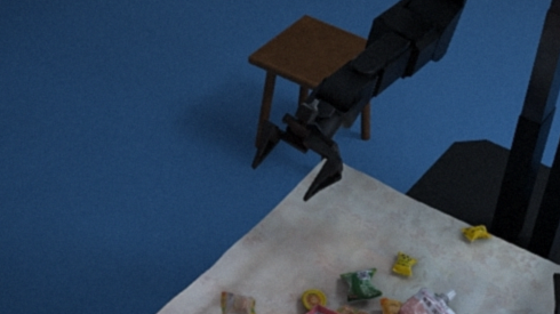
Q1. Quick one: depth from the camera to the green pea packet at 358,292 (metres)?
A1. 1.54

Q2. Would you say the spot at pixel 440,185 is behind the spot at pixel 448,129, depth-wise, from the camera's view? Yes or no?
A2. no

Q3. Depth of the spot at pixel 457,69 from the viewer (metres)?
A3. 3.17

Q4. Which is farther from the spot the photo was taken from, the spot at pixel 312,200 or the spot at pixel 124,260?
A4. spot at pixel 124,260

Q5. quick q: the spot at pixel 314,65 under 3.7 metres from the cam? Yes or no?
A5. yes

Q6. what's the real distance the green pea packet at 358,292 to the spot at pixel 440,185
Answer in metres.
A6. 0.84

